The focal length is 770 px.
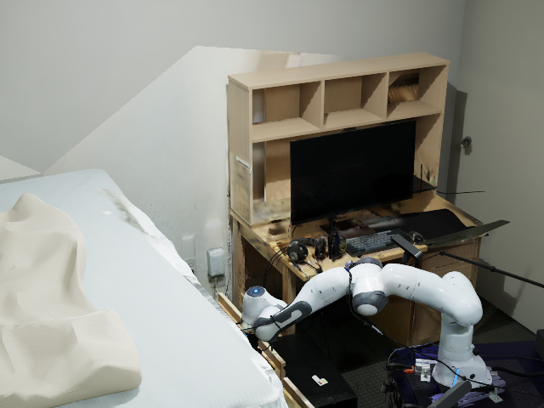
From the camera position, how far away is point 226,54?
3.982 metres

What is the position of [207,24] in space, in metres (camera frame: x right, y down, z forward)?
(-0.322, -0.902, 3.873)

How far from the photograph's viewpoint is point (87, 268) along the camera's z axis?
2759mm

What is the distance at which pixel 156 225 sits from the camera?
4.152 m

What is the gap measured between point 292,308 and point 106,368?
84.3 centimetres

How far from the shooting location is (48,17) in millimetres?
3498

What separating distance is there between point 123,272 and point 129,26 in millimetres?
1462

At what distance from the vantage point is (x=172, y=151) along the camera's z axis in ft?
13.240

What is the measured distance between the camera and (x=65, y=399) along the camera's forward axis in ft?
6.690

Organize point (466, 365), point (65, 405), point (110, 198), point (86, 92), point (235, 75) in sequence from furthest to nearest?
point (235, 75), point (86, 92), point (110, 198), point (466, 365), point (65, 405)

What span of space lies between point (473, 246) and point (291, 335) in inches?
48.32

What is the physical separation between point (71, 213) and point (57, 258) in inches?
21.36

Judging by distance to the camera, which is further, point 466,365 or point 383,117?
point 383,117

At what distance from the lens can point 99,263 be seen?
2.795 m

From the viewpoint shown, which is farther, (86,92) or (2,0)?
(86,92)

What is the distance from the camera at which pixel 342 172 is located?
3.839 m

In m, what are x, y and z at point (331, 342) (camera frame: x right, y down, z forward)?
(0.341, 0.802, 4.453)
